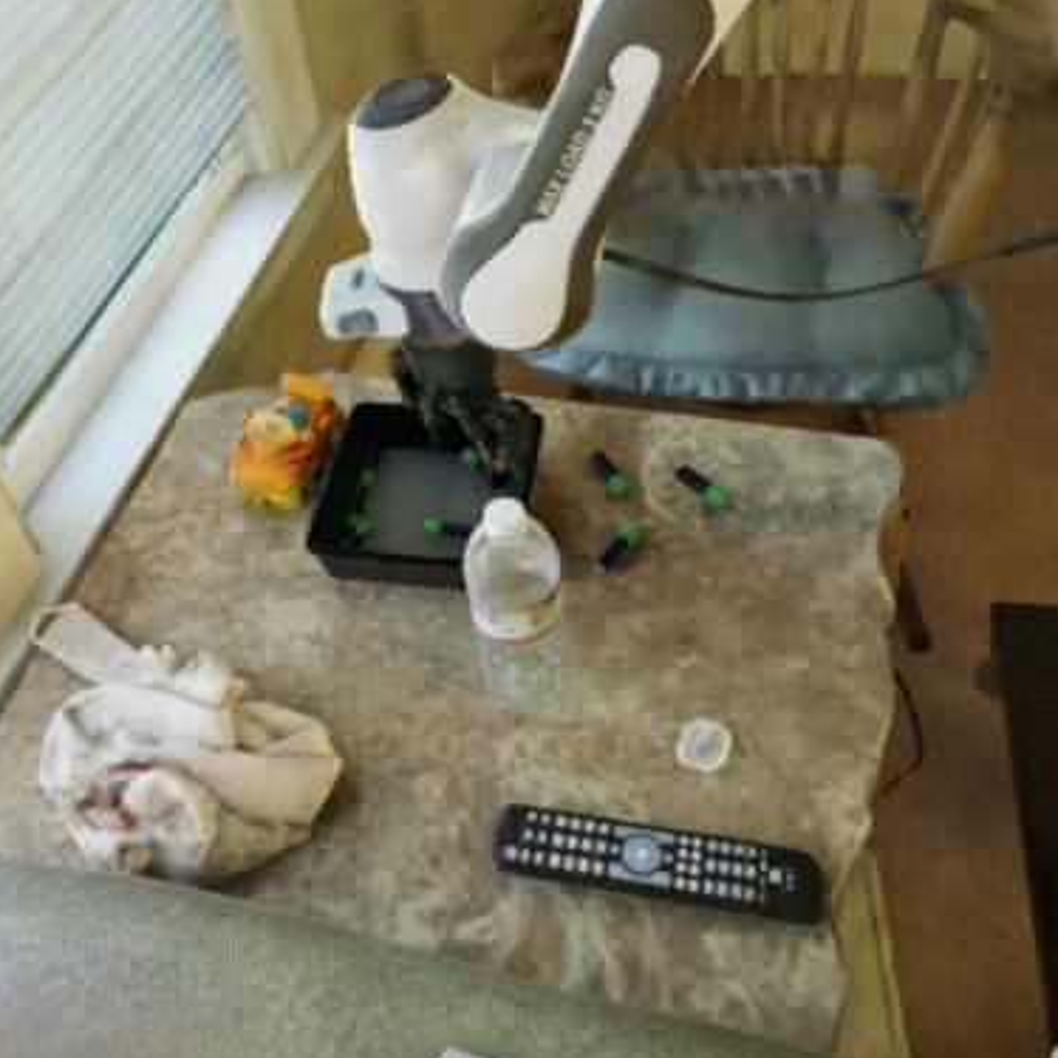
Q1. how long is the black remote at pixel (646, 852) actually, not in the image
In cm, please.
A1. 21.1

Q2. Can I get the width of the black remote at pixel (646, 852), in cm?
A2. 4.5

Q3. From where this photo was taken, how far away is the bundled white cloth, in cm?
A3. 84.9

